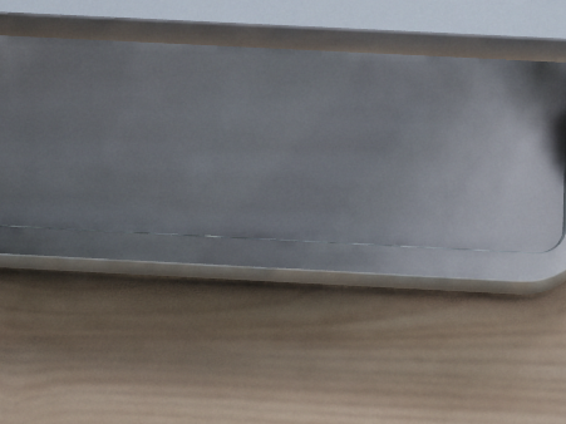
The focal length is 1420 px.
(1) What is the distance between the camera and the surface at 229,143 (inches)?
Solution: roughly 17.9 inches
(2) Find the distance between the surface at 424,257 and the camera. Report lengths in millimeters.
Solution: roughly 433 millimeters
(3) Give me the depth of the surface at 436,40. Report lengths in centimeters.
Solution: roughly 28.6 centimeters
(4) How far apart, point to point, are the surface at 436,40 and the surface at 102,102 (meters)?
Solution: roughly 0.200 meters
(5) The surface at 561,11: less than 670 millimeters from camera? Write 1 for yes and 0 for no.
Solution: 1
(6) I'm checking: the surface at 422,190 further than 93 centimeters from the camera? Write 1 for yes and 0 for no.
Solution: 0
